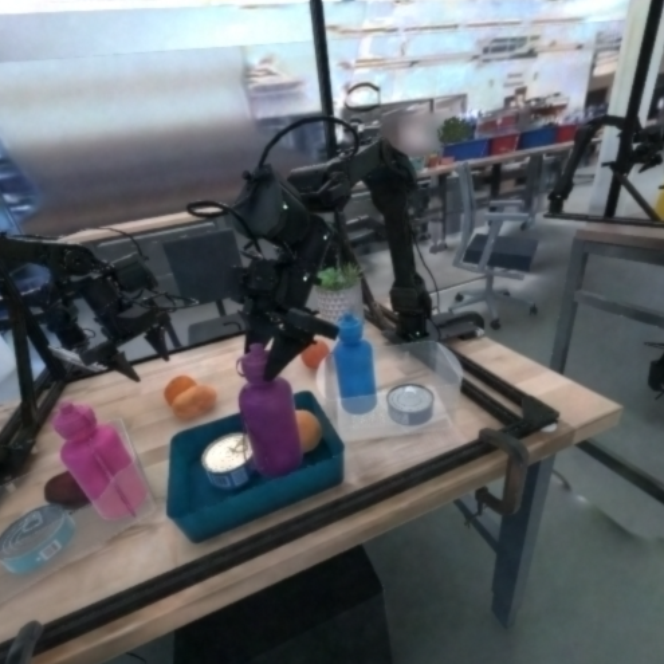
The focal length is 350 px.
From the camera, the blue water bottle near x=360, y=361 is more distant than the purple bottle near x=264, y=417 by 16.0 centimetres.
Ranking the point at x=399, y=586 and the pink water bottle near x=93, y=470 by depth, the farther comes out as the point at x=399, y=586.
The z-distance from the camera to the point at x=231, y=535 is 46.9 centimetres.
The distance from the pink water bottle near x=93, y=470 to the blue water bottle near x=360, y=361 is 42.5 centimetres.
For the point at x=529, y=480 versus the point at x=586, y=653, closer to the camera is the point at x=529, y=480.
